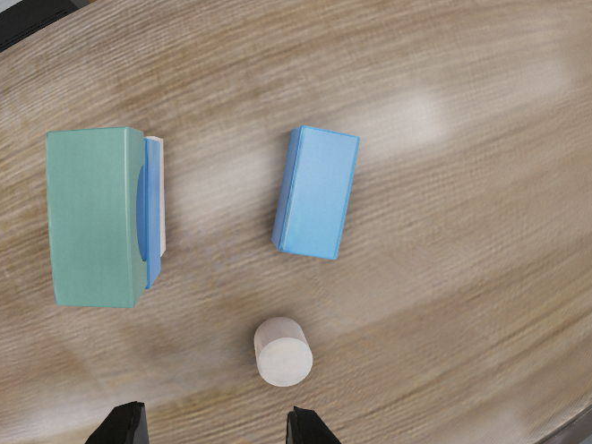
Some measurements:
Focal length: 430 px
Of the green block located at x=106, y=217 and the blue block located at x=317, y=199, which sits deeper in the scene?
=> The blue block.
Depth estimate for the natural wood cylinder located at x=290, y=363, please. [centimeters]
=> 21.1 centimetres.
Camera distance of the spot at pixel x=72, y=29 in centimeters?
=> 19.7 centimetres.
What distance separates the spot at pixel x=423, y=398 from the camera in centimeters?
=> 26.3 centimetres.
